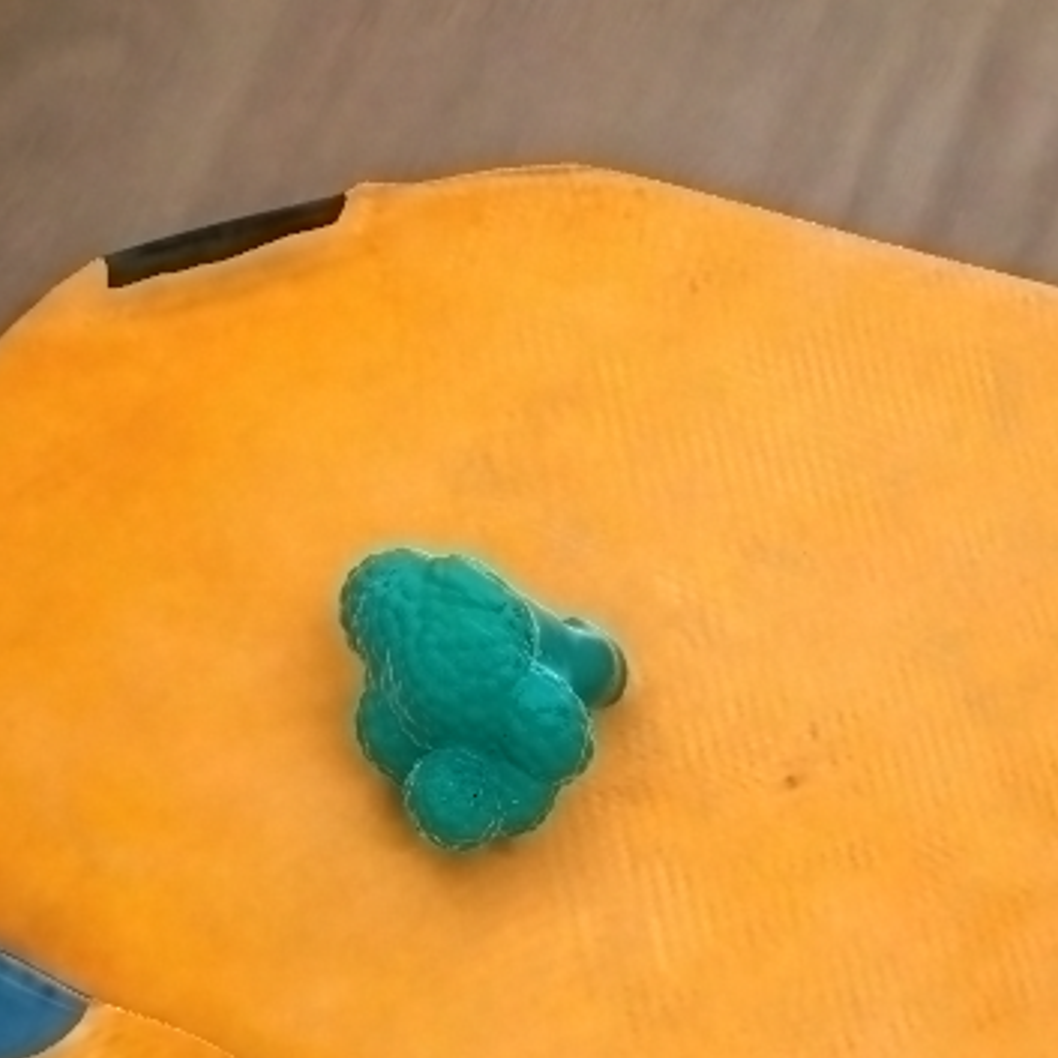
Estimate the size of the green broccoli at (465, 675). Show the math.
Actual size ≈ 3.7 cm
Edge pixels: (404, 787), (513, 590)
Size in the image = √((513 − 404)² + (787 − 590)²) = 225 px
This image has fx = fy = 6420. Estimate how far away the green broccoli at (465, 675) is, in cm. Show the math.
Depth = focal length × actual size / size in the image = 6420 × 3.7 / 225 = 105.6 cm
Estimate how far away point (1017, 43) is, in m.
1.20
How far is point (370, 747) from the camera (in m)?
1.06
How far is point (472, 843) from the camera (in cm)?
104.8
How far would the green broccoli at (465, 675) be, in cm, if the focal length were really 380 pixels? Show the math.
Depth = focal length × actual size / size in the image = 380 × 3.7 / 225 = 6.2 cm
